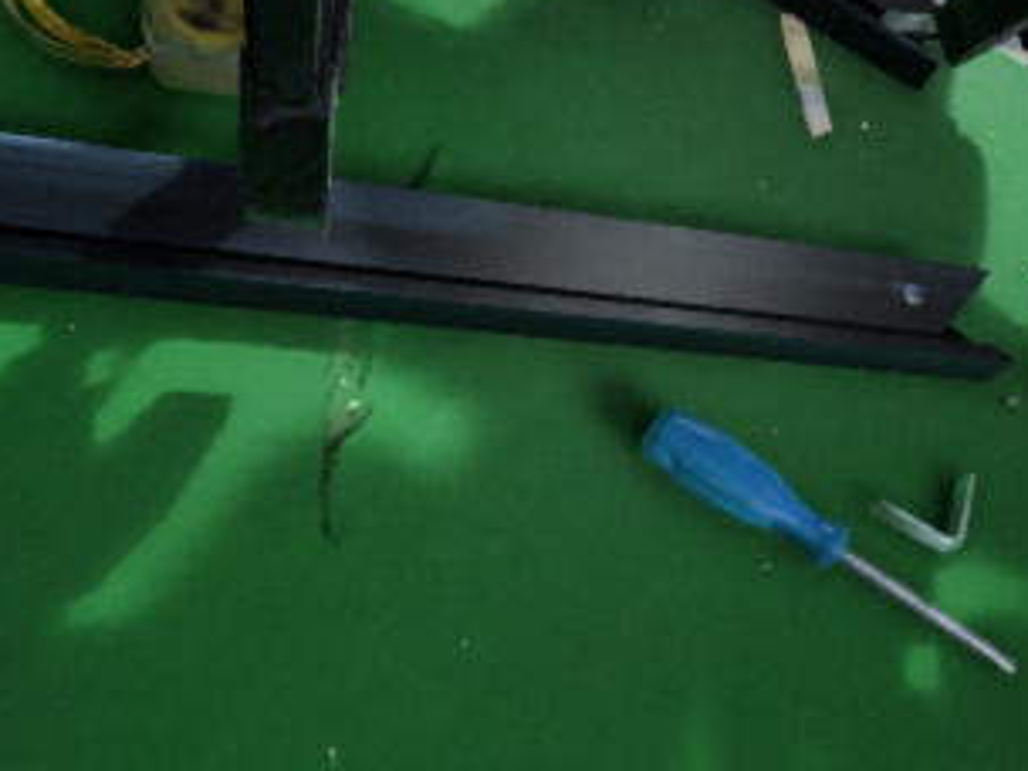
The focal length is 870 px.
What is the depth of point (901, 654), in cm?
36.7
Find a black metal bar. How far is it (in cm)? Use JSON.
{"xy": [725, 278], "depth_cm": 40.3}
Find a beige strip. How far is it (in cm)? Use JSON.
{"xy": [813, 109], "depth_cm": 52.2}
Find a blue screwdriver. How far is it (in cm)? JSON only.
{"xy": [769, 505], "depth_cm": 35.7}
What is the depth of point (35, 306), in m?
0.338
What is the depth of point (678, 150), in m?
0.477
